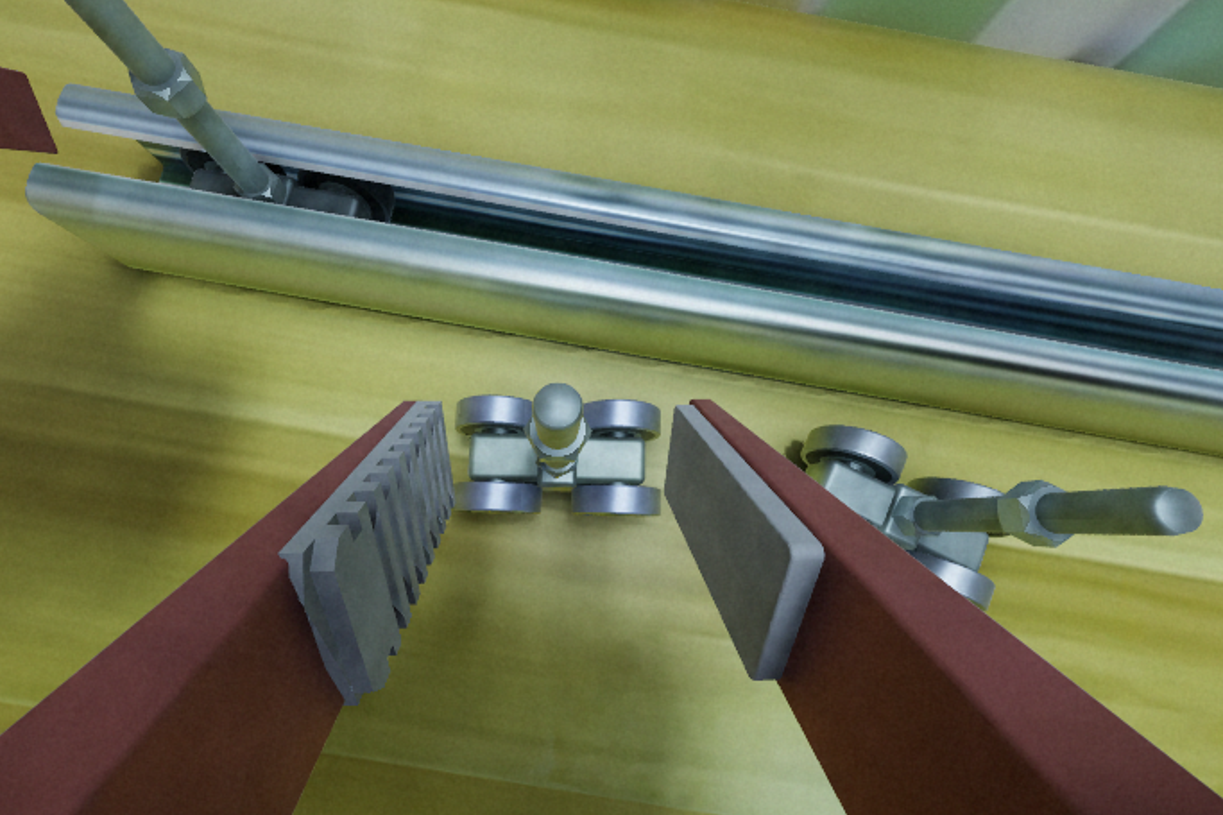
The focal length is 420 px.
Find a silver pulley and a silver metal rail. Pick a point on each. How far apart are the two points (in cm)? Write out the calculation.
Silver pulley: pixel (555, 445), depth ≈ 10.2 cm
Silver metal rail: pixel (638, 242), depth ≈ 18.9 cm
Gap across the image ≈ 10.3 cm
Depth gap = 18.9 - 10.2 = 8.7 cm
Total distance = √(gap across the image² + depth gap²) = √(10.3² + 8.7²) = 13.5 cm
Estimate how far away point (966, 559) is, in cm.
15.6
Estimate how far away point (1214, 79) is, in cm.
22.8
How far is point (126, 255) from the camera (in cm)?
17.3
